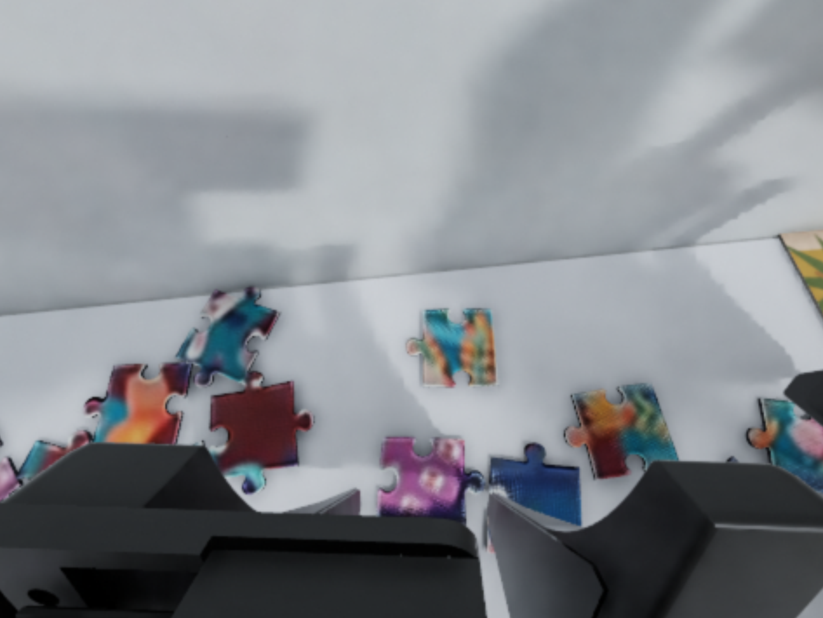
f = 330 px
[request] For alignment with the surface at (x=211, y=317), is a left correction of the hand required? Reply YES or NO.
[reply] YES.
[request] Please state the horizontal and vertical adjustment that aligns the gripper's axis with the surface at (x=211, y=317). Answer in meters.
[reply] It's 0.130 meters left and 0.057 meters up in the gripper's frame.
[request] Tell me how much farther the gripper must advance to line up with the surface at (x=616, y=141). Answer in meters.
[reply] 0.052 meters from the fingertips.
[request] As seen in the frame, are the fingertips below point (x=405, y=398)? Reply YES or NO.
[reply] YES.
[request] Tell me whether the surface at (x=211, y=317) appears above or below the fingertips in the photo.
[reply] The surface at (x=211, y=317) appears above the fingertips in the photo.
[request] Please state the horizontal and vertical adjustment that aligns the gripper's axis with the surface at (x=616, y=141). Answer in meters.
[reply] In the end effector's frame, pointing the fingers straight at the surface at (x=616, y=141) calls for a shift of 0.077 meters right and 0.146 meters up.
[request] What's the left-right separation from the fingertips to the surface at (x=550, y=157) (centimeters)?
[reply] Around 5.2 centimeters right.
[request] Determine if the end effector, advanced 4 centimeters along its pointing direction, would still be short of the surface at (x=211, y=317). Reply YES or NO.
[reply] YES.
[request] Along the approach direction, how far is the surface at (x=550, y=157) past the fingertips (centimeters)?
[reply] Looks like 5.2 centimeters.
